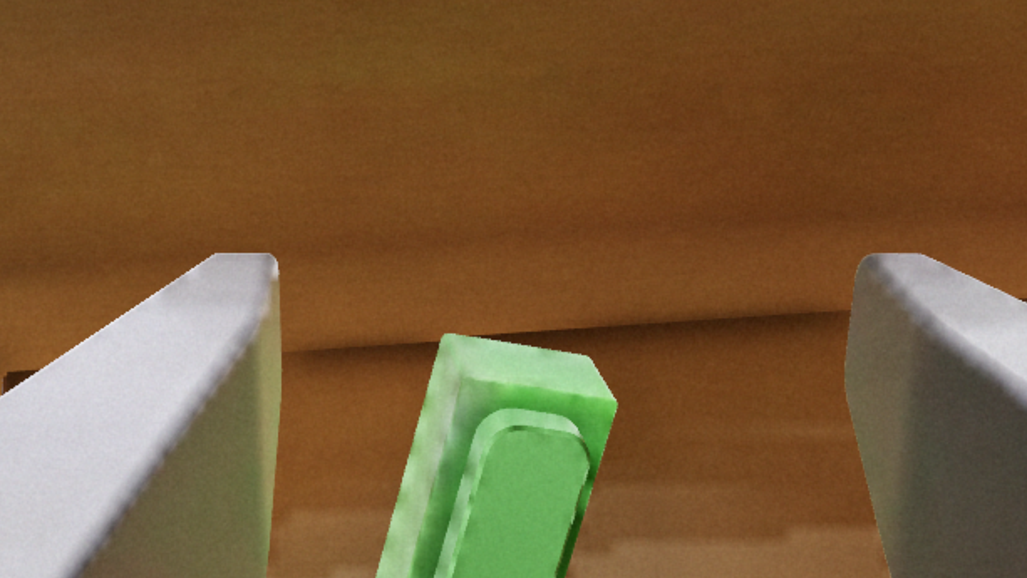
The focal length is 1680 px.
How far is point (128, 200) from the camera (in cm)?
21.6
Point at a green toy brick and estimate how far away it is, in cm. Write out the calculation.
Pixel: (521, 419)
Edges: (400, 486), (577, 535)
Size in the image = √((577 − 400)² + (535 − 486)²) = 184 px
Real size ≈ 1.8 cm
Depth = focal length × real size / size in the image = 1680 × 1.8 / 184 = 16.4 cm
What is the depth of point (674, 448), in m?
0.262
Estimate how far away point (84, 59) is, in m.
0.184
